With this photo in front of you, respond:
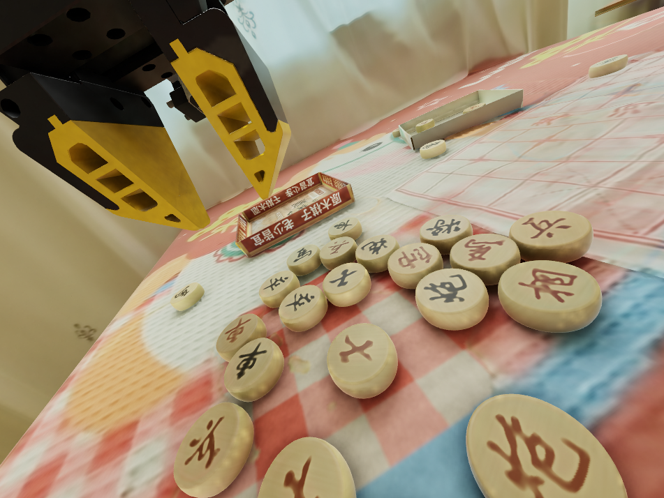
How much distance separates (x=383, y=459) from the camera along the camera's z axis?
0.068 meters

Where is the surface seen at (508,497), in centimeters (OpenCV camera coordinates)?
(3.5, 5.0, 4.7)

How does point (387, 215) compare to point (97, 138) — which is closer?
point (97, 138)

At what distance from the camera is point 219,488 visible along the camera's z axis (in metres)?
0.076

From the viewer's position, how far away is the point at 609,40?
357mm

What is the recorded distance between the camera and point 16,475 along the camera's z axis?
12.5 cm

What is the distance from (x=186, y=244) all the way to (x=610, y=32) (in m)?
0.787

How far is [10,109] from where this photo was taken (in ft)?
0.291

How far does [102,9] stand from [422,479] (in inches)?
6.64

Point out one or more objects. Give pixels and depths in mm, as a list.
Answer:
- red advisor chess disc (360, 363): 84 mm
- red chariot (238, 328): 132 mm
- black cannon chess disc (452, 303): 89 mm
- red brown printed box (272, 218): 315 mm

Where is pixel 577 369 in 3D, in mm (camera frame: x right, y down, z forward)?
(69, 34, 67)

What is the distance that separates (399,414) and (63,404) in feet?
0.739

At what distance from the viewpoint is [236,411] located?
0.089 m

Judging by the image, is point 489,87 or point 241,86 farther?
point 489,87

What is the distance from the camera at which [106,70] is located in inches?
4.47

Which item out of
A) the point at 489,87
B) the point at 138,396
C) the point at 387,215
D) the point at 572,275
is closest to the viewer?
the point at 572,275

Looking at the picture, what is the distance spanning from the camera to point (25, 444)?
142mm

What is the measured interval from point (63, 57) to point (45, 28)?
1.7 cm
